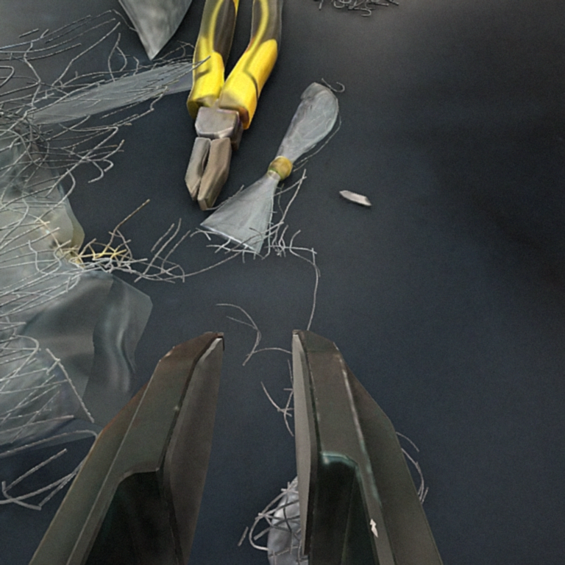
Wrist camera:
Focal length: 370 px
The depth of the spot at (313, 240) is 7.4 in.
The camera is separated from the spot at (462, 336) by 6.6 in.
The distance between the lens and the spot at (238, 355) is 6.5 in.
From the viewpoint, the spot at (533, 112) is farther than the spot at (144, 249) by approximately 1.6 in.
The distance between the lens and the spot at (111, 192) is 7.9 in.
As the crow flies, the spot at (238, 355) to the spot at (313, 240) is 2.7 in.
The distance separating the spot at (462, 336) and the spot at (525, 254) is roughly 2.3 in.
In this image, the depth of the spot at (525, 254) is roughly 7.3 in.
